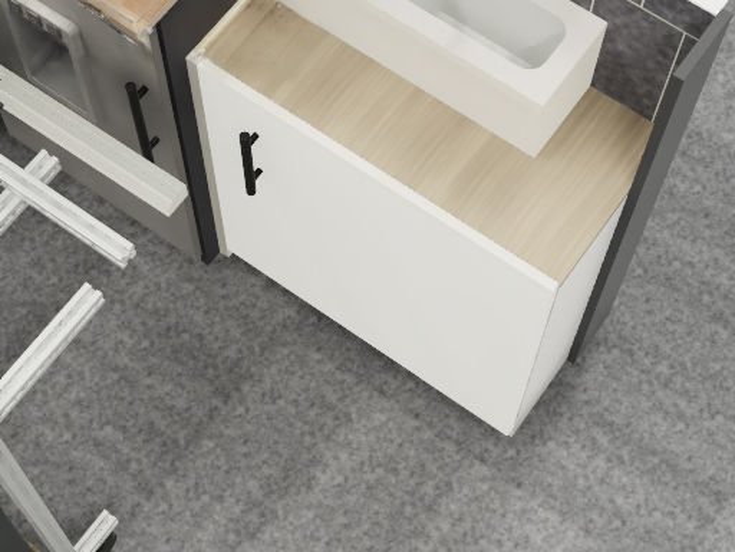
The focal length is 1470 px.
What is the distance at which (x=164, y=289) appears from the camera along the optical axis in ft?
6.555

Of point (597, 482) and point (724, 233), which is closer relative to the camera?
point (597, 482)

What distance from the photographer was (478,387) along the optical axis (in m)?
1.812

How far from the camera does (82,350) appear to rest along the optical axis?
6.429 ft

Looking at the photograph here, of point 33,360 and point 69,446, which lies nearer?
point 33,360

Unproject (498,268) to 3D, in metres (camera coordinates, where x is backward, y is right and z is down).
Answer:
(-1.509, 0.135, -0.008)

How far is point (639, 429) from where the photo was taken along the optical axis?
192.4 cm

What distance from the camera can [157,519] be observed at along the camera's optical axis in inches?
73.40

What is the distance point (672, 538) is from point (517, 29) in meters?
0.714

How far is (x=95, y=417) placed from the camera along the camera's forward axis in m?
1.920

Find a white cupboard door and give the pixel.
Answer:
[468, 354]

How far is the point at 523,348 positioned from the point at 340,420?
0.373 metres

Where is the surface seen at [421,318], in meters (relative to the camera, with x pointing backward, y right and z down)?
(-1.751, 0.064, 0.050)

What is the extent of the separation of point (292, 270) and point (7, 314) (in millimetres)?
399

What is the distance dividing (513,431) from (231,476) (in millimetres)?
367

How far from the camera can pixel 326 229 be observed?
1.716 m

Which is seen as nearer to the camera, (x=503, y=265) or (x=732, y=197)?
(x=503, y=265)

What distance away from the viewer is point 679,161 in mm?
2093
